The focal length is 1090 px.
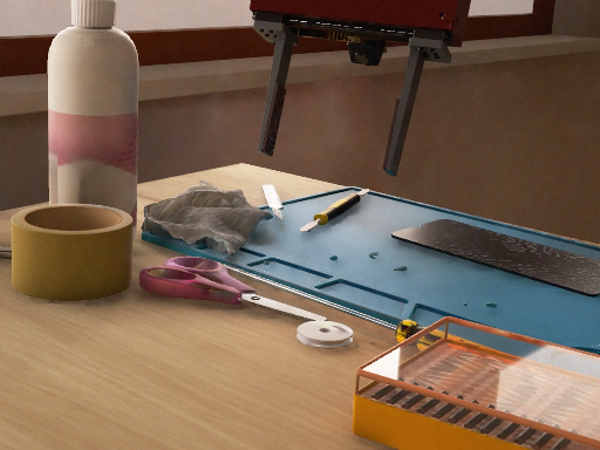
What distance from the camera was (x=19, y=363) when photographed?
1.760 ft

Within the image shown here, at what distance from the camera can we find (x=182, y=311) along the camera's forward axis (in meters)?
0.622

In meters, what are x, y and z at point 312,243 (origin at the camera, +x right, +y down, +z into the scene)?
(0.009, 0.013, 0.762)

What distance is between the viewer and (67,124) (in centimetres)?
69.3

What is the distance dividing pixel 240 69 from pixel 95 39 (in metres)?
0.547

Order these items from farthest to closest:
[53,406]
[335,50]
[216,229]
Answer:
[335,50]
[216,229]
[53,406]

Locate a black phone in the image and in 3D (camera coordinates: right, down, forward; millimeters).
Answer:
(500, 258), at (136, 23, 739)

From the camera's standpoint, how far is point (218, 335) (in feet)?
1.931

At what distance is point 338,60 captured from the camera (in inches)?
53.84

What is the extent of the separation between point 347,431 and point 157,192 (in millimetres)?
444

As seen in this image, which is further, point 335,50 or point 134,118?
point 335,50

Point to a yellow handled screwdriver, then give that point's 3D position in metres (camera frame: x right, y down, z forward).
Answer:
(410, 328), at (0.059, 0.055, 0.584)

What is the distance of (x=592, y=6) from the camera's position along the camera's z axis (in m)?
1.916

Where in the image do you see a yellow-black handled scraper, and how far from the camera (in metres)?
[320, 217], 0.806 metres

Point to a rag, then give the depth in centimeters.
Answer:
(216, 216), 75.4 centimeters

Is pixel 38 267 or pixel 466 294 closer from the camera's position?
pixel 38 267

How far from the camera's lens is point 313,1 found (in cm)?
83.4

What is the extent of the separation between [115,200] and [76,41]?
10.5 centimetres

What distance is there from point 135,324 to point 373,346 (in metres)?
0.131

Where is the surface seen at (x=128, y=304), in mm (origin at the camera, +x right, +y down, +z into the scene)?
(-99, 46, 629)

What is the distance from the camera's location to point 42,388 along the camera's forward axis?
0.510m

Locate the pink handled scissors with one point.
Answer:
[217,280]
